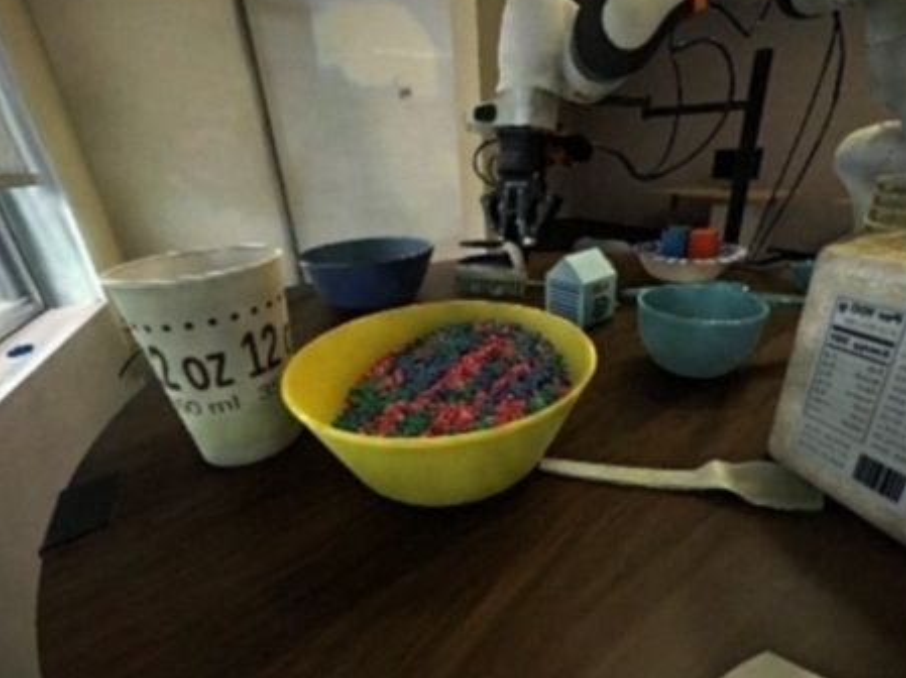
(1) The teal measuring cup located at (705, 313) from the white container located at (218, 333), distance? Use a full sentence.
Solution: The distance separating the teal measuring cup located at (705, 313) and the white container located at (218, 333) is roughly 36.4 centimeters.
(2) width of the yellow bowl located at (392, 467)? Use a full sentence.
Solution: Width-wise, the yellow bowl located at (392, 467) comes in at 14.2 centimeters.
(3) Camera-wise, the white spoon located at (794, 495) or the scrub brush located at (499, 279), which is closer? Use a full sentence.
Solution: The white spoon located at (794, 495) and the scrub brush located at (499, 279) differ in depth, and the closer of them is the white spoon.
(4) The yellow bowl located at (392, 467) or the white container located at (218, 333), which one's closer? Use a full sentence.
Solution: Comparing the white container located at (218, 333) with the yellow bowl located at (392, 467), the nearer to the camera is the yellow bowl.
